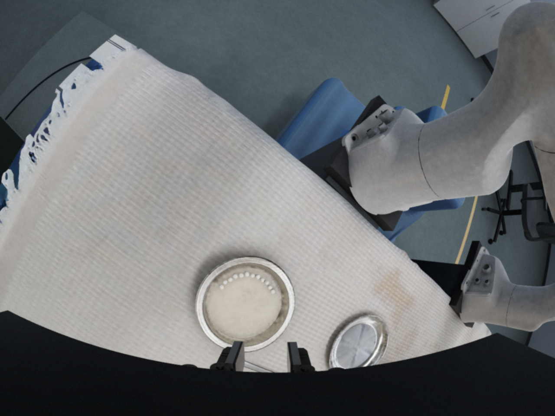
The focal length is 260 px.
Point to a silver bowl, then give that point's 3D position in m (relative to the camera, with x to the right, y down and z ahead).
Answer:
[223,309], at (-0.073, 0.137, 0.321)

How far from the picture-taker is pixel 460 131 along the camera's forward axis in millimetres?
219

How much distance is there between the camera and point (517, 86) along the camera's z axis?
0.429 ft

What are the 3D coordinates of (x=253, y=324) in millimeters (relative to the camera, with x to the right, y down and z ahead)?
(-33, 165, 334)

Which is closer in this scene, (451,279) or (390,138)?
(390,138)

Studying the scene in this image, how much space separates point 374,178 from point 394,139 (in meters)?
0.067

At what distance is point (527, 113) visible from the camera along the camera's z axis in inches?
5.21

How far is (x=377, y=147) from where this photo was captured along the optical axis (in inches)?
13.51

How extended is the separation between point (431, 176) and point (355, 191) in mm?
141

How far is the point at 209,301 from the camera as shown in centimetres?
31.5

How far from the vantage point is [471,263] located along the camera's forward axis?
21.30 inches

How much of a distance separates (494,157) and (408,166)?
0.397ft

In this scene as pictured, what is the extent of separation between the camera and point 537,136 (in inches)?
5.43

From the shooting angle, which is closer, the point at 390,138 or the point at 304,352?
the point at 304,352

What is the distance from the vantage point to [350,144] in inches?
15.79

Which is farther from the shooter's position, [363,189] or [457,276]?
[457,276]

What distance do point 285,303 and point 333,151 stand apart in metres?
0.303

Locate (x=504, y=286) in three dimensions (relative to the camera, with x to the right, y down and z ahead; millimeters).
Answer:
(568, 195, 436)
